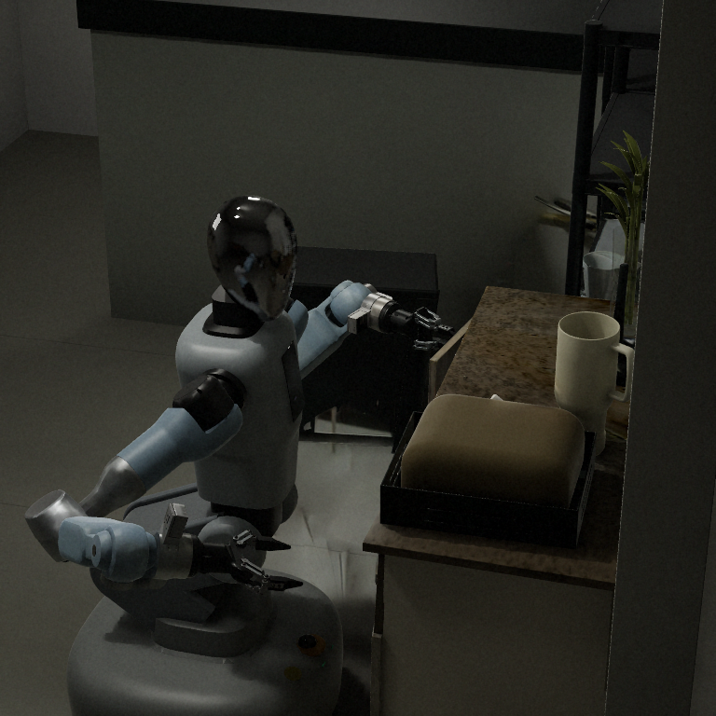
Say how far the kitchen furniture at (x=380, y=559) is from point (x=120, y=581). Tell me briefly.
Just about 1.4 feet.

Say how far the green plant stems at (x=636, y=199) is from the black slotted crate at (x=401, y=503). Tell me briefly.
Just about 3.0 feet.

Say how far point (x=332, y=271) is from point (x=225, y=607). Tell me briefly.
Just about 4.7 feet.

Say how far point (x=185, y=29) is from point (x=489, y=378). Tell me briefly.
Just about 7.1 feet.

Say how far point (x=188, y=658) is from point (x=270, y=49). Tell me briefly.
Just about 7.0 feet.

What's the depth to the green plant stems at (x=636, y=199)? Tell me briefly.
Depth: 11.4 feet.

